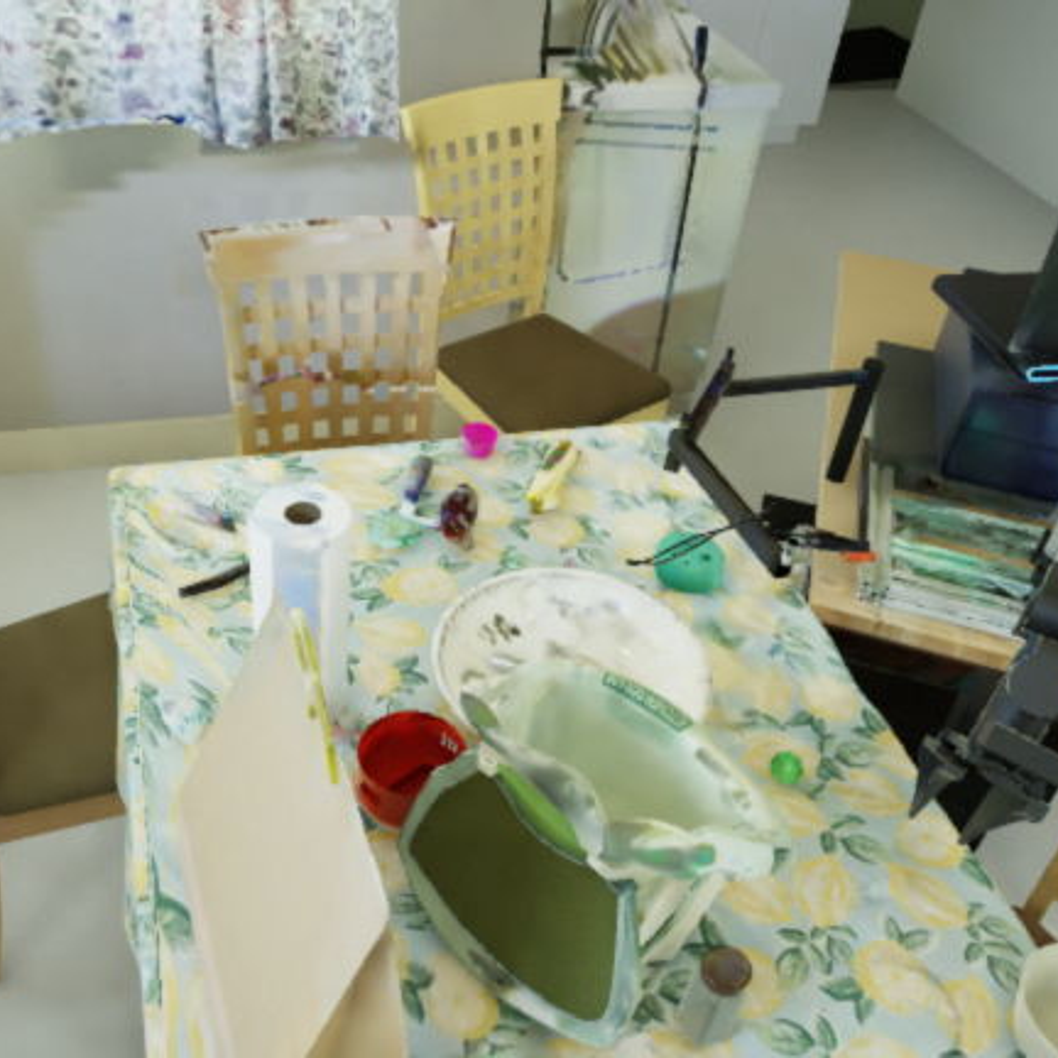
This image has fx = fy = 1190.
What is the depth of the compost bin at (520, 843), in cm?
116.5
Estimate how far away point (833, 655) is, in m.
1.558
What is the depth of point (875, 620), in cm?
161.6
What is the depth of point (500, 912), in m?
1.112
